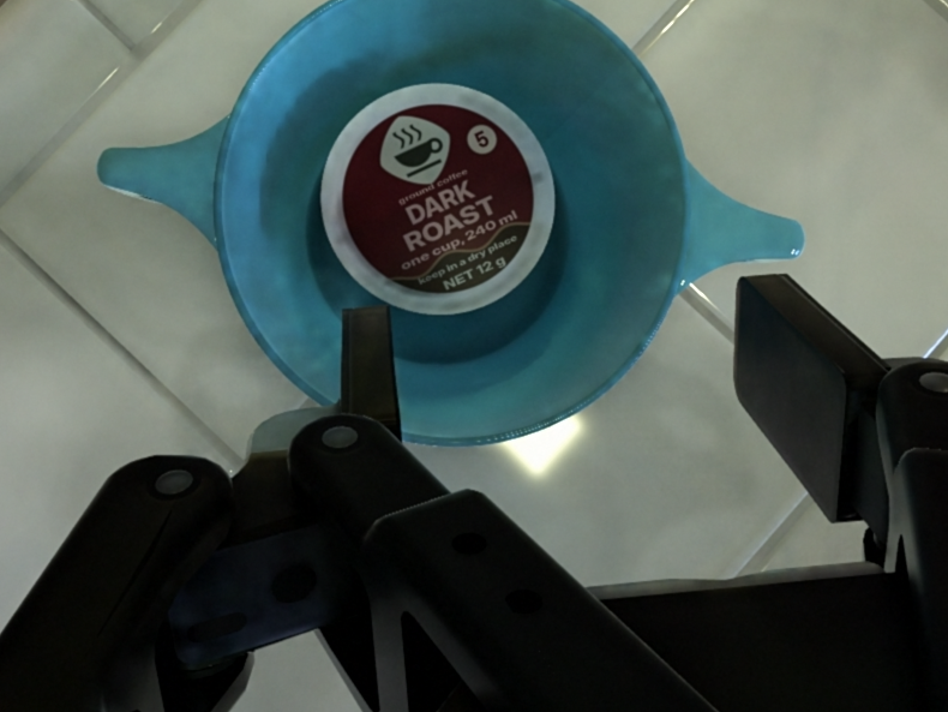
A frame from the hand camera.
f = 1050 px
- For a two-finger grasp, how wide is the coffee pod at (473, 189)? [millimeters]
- 50 millimetres.
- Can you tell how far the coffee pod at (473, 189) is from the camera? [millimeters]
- 225 millimetres.
